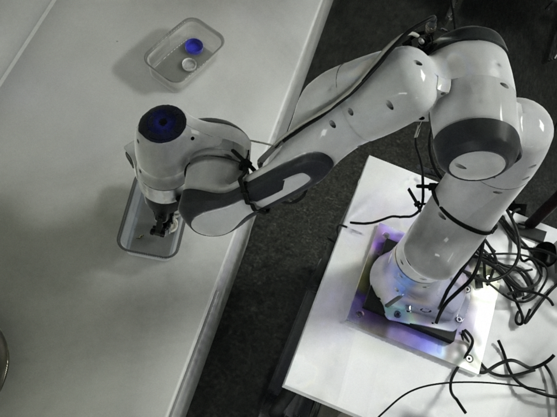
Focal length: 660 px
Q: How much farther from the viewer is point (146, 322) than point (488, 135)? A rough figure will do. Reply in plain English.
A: Point (146, 322) is farther by 0.4 metres.
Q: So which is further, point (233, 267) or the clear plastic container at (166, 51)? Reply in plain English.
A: It's point (233, 267).
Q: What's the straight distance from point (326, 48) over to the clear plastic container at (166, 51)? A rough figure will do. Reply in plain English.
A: Around 1.4 metres, point to point.
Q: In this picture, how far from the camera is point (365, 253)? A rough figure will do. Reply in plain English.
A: Maybe 1.5 metres.
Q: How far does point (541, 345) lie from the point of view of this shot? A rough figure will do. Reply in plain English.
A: It's about 1.5 metres away.
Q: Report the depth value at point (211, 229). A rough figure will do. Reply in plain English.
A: About 1.0 metres.
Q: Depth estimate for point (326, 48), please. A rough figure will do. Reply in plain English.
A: It's about 2.7 metres away.
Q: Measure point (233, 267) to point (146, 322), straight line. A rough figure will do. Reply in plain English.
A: I'd say 0.5 metres.
